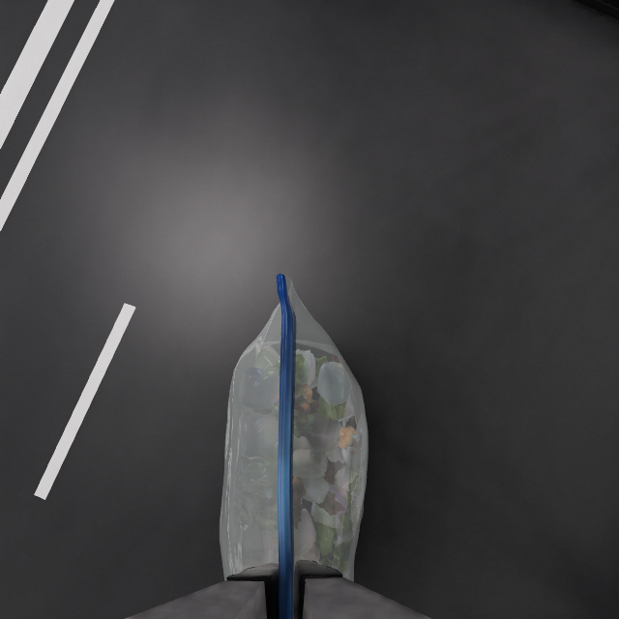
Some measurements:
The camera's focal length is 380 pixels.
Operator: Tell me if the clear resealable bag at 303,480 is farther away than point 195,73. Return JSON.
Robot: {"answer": false}
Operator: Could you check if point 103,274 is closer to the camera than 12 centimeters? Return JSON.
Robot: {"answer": false}
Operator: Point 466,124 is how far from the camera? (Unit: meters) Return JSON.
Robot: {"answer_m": 0.284}
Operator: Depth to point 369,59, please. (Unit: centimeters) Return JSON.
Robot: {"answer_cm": 28.6}
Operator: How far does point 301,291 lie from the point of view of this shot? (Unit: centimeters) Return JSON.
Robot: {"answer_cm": 27.6}
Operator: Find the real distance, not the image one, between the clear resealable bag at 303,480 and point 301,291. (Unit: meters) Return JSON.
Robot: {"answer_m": 0.155}
